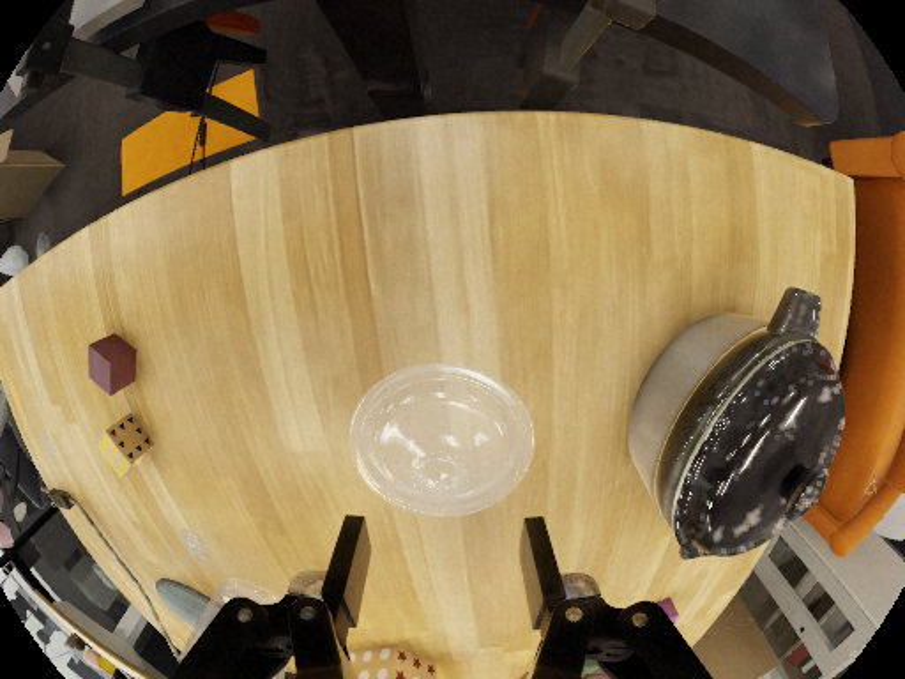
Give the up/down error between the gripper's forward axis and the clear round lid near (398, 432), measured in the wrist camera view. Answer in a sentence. The clear round lid near (398, 432) is 0.017 meters up.
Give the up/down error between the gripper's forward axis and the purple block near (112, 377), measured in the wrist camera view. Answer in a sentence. The purple block near (112, 377) is 0.040 meters up.
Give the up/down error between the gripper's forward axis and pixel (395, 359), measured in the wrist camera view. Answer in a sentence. Pixel (395, 359) is 0.046 meters up.
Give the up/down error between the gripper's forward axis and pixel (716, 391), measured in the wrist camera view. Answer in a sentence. Pixel (716, 391) is 0.051 meters up.
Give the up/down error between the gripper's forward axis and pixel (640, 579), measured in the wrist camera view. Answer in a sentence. Pixel (640, 579) is 0.162 meters down.
